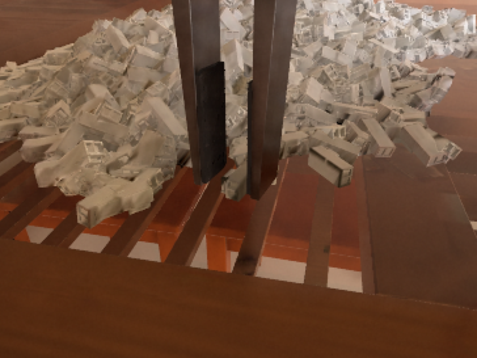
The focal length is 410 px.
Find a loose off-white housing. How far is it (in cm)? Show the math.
Location: (328, 165)
Edge pixels: (322, 175), (338, 154)
Size in pixels = √((338 − 322)² + (175 − 154)²) = 26 px
Real size ≈ 1.4 cm
Depth = focal length × real size ÷ size in pixels = 410 × 1.4 ÷ 26 = 22.1 cm
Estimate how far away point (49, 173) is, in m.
0.211
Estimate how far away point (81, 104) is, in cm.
26.2
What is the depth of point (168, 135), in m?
0.211
